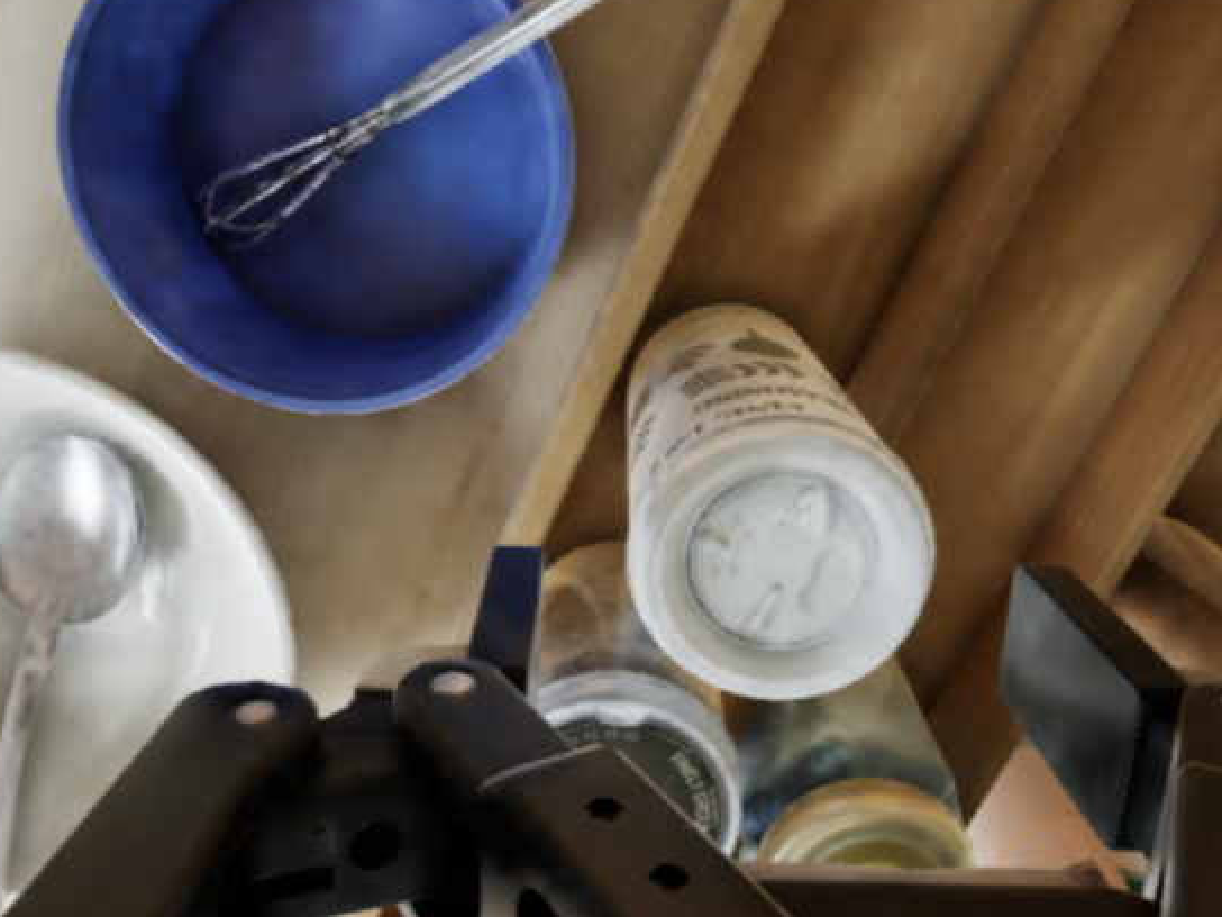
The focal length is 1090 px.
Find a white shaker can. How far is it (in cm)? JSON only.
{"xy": [771, 461], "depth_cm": 17.1}
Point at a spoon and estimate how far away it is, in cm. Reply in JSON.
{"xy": [46, 522], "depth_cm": 28.6}
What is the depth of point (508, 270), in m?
0.27
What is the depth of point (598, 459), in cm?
28.5
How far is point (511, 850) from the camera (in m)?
0.09
